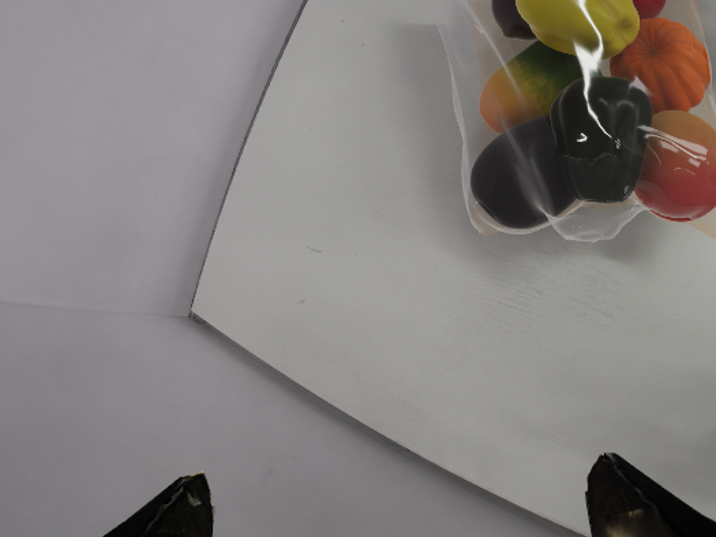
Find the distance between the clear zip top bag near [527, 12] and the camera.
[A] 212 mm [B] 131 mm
A
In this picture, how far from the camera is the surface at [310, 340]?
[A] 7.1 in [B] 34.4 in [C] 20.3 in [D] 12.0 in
C
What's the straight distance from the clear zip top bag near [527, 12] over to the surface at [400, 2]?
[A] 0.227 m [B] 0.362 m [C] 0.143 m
B
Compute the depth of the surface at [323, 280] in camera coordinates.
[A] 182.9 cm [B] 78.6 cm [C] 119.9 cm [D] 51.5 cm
D
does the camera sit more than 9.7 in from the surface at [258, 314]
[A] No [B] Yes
B
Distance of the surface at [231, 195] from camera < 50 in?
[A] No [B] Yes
B
